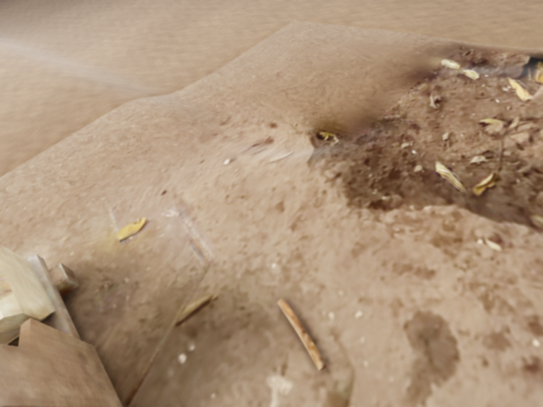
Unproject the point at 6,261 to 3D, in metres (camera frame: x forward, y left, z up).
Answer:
(0.347, 0.291, -0.064)

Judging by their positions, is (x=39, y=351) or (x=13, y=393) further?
(x=39, y=351)

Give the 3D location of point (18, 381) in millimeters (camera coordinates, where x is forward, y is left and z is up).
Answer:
(211, 169, -119)

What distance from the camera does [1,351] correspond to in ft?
0.711

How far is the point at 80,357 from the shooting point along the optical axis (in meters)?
0.308

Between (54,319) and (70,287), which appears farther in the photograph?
(70,287)

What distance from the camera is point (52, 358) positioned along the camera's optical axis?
0.265 meters

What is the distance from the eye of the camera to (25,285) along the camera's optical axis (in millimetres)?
347

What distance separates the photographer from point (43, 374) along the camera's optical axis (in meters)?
0.240

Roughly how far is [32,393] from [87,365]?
0.327ft

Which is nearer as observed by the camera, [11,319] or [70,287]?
[11,319]

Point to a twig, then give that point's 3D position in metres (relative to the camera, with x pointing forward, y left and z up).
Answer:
(321, 366), at (0.307, -0.048, -0.158)

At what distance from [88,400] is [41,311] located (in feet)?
0.391

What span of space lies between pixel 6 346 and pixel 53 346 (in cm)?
6.0

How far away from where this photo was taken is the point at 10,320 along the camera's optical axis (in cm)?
29.3

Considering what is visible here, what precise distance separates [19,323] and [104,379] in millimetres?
98

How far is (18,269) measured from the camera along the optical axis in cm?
35.9

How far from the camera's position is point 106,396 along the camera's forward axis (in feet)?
0.989
